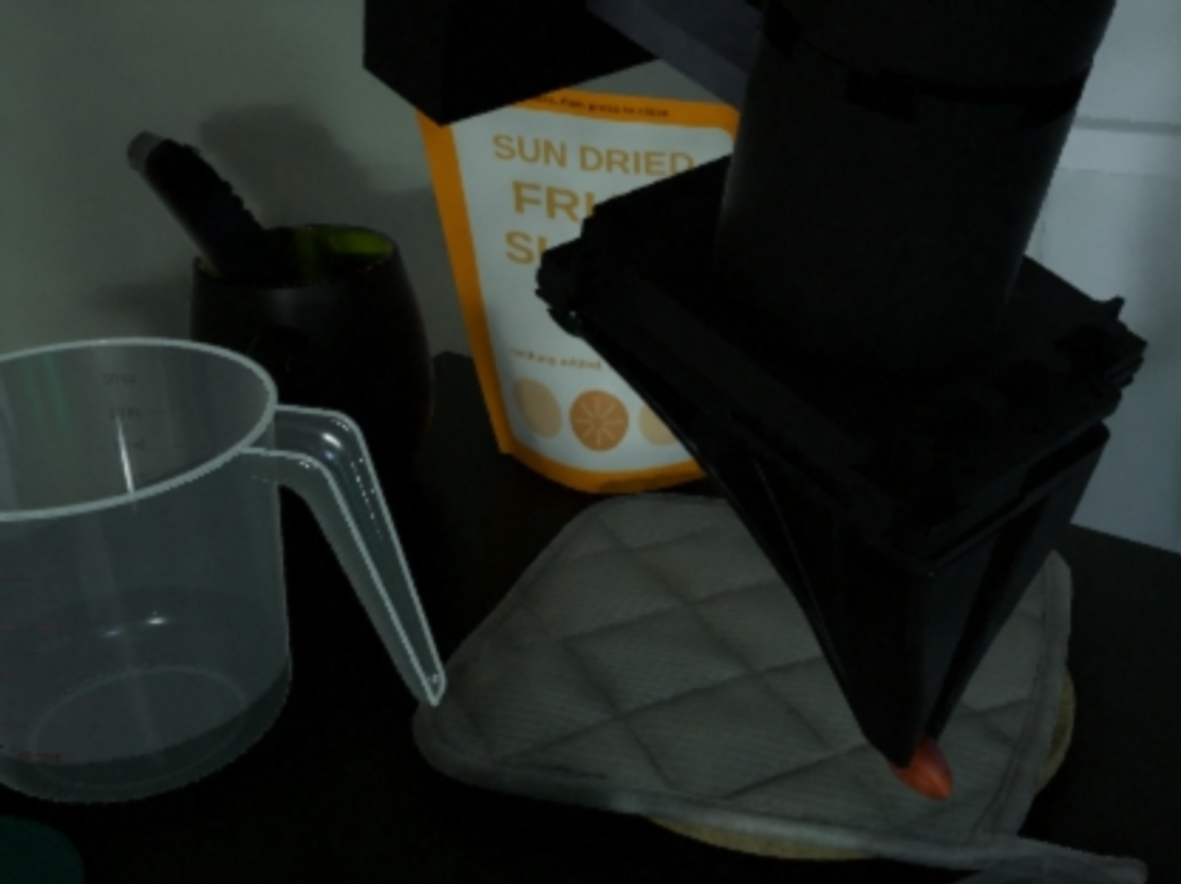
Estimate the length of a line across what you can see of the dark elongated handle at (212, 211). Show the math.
Physical size ≈ 2.7 cm
Endpoints: (183, 235), (233, 195)
Apparent size = √((233 - 183)² + (235 - 195)²) = 64 px
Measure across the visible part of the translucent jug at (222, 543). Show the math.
Physical size ≈ 14.5 cm
Endpoints: (222, 349), (222, 767)
Apparent size = 767 - 349 = 418 px
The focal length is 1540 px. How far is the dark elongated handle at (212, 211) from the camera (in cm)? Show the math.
Distance from the camera = focal length · physical size / apparent size = 1540 · 2.7 / 64 = 65.0 cm
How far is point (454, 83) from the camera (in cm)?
29.4
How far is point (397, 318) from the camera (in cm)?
66.1
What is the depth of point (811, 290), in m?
0.27
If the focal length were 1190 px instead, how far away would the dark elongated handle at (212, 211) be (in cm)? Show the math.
Distance from the camera = focal length · physical size / apparent size = 1190 · 2.7 / 64 = 50.2 cm
